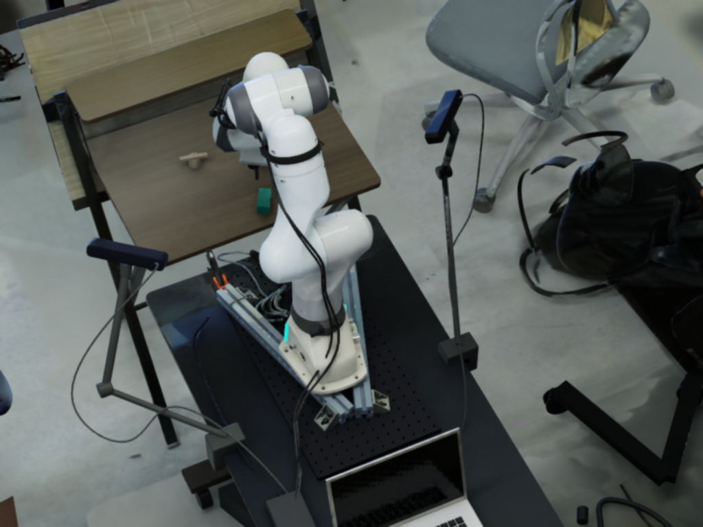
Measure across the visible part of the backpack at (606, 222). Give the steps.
Real span ≈ 42.4 cm
Edge pixels: (602, 131), (609, 276)
Span in pixels = √((609 − 602)² + (276 − 131)²) = 145 px
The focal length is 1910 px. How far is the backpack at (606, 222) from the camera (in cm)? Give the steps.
Depth = focal length × real span / span in pixels = 1910 × 42.4 / 145 = 558.5 cm
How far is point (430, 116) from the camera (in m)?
5.792
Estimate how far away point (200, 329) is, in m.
4.382
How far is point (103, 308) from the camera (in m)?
5.418
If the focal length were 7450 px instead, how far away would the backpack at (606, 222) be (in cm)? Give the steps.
Depth = focal length × real span / span in pixels = 7450 × 42.4 / 145 = 2178.5 cm
